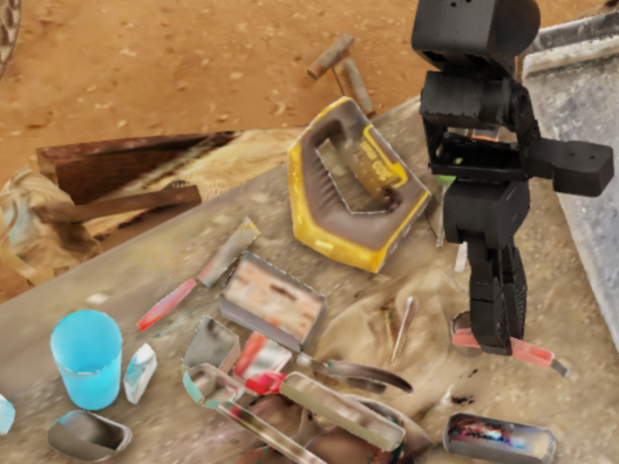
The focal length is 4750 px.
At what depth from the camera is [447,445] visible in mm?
4514

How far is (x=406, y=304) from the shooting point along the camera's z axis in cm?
460.8

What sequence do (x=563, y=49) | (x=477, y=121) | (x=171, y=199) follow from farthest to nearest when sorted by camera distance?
(x=171, y=199) > (x=563, y=49) > (x=477, y=121)

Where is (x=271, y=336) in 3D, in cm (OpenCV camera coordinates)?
(-3.7, 10.1, 459.2)

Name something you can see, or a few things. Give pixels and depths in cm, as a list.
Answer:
- flat rectangular case (285,302): 457.9 cm
- blue plastic cup (83,355): 457.5 cm

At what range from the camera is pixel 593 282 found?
14.941ft

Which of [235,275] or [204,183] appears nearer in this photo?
[235,275]

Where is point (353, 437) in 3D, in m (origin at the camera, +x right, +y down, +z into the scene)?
(0.042, 0.195, 4.498)

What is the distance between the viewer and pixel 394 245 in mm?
4625

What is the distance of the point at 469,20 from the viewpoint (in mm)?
4307

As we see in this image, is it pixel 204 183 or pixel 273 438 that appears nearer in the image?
pixel 273 438

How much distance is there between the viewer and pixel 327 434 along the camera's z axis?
14.796 feet

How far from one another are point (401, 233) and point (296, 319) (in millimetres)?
143

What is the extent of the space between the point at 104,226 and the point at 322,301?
2.273 ft

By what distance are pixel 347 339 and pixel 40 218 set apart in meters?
0.70

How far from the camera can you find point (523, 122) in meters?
4.35

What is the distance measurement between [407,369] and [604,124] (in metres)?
0.31

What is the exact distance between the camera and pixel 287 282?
4.59m
